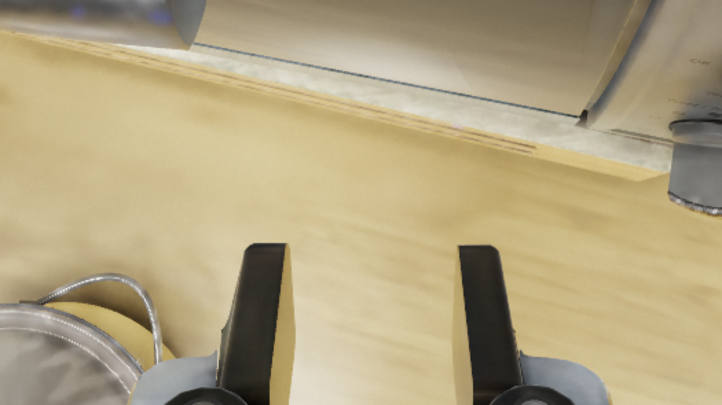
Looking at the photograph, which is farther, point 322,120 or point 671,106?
point 322,120

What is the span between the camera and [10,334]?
1.229 feet

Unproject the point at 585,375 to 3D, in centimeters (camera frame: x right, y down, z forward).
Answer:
(3.0, 2.4, 14.1)

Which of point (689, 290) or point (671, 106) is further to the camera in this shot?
point (689, 290)

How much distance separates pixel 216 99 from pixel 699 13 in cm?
24.8

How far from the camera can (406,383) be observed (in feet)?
1.358

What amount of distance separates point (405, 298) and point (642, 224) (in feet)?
0.322

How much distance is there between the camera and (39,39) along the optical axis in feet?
1.374

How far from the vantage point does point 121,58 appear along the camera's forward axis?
415 millimetres

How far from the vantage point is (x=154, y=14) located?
0.168 m

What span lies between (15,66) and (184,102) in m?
0.074

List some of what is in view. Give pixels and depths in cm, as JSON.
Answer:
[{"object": "metal pot", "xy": [121, 334], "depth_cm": 39.1}]

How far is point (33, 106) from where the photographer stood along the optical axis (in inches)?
17.06

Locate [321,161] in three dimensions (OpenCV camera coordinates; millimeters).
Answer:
(-16, -17, 420)

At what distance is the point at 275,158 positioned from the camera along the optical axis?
422 millimetres

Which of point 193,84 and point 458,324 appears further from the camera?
point 193,84

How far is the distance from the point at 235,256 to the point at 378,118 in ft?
0.268

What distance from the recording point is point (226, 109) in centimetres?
42.4
